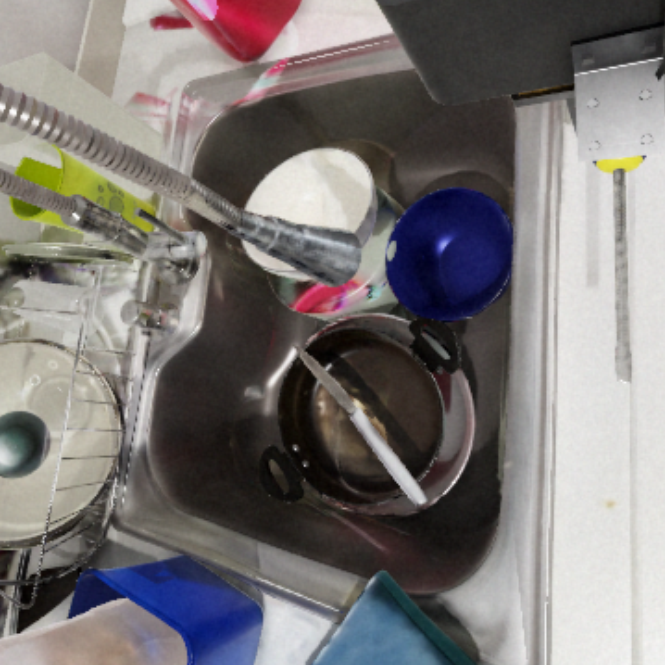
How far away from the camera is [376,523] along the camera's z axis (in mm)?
584

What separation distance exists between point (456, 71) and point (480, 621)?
358 millimetres

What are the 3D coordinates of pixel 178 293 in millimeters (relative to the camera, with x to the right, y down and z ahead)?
(-168, -43, 562)

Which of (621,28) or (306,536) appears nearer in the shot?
(621,28)

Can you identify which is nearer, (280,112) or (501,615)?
(501,615)

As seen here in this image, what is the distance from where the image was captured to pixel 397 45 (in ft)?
1.61

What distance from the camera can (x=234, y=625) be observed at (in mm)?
426

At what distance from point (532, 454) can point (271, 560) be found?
22.8 cm

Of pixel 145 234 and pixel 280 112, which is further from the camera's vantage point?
pixel 280 112

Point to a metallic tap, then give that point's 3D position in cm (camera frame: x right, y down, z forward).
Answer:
[325,247], at (-0.7, -6.2, 38.0)

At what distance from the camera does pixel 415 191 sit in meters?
0.66

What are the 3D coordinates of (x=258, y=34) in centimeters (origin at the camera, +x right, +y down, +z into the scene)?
(-7.6, -30.9, 51.4)

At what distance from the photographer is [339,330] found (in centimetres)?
57.2

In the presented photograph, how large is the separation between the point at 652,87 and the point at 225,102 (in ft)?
1.52

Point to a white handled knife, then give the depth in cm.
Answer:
(380, 447), 53.3 cm

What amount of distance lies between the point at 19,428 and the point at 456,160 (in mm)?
545

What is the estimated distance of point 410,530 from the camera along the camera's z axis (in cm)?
57.7

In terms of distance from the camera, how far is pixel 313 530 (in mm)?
536

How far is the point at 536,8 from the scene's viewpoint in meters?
0.18
